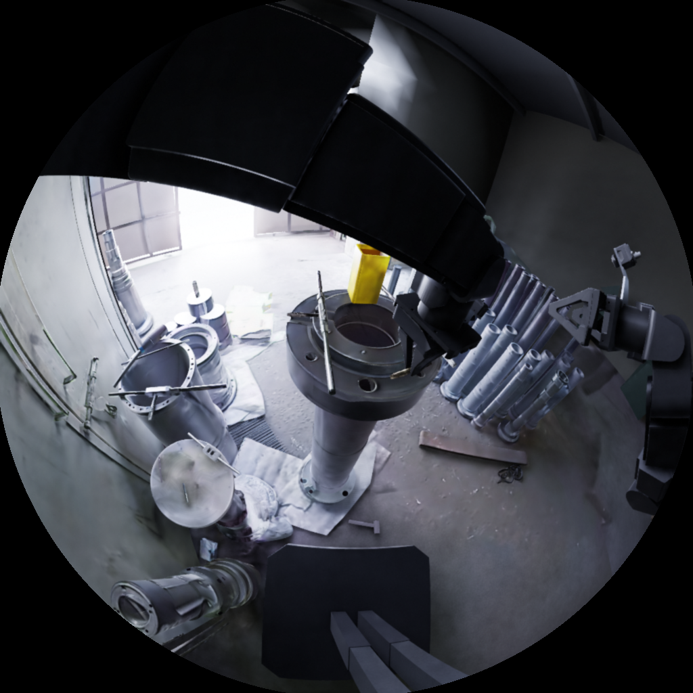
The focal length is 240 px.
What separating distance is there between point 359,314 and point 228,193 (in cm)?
39.6

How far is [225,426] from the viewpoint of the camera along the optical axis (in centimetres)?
88.1

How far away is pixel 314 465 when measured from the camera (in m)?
0.800

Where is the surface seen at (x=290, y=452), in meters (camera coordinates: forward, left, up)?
(1.139, 0.286, -0.542)

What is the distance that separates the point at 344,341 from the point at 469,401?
4.513ft

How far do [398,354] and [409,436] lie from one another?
1.124 meters

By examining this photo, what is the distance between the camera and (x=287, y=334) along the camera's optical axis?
0.378 meters

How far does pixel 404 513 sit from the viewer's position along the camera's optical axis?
0.983 m

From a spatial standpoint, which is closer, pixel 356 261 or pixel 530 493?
pixel 356 261

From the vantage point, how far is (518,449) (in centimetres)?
131.1

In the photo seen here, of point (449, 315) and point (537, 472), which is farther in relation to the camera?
point (537, 472)

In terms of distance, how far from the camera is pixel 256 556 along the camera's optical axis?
72.6 cm

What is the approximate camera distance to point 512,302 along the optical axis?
1227 millimetres

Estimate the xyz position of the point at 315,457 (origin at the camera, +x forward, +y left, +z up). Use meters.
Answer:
(0.727, 0.100, -0.362)

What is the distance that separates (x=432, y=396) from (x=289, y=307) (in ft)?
4.358

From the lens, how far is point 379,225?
126 millimetres

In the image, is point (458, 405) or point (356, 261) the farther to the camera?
point (458, 405)
